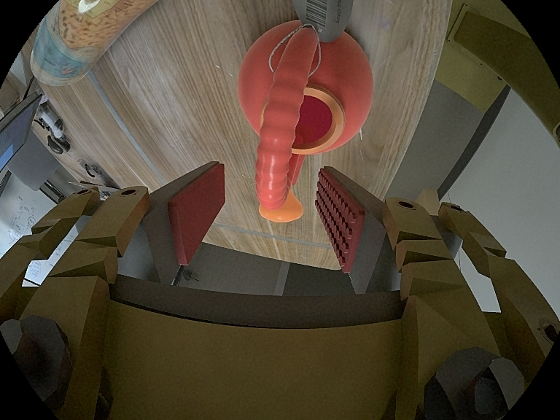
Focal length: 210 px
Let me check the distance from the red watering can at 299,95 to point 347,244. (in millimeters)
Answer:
64 millimetres.
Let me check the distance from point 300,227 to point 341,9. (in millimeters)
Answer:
428 millimetres.
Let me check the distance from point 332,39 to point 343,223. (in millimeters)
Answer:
122 millimetres.
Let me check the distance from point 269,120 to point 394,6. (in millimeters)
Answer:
161 millimetres.
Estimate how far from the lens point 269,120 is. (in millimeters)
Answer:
83 millimetres.
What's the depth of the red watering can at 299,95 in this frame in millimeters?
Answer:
80 millimetres.
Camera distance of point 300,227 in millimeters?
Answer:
478 millimetres.
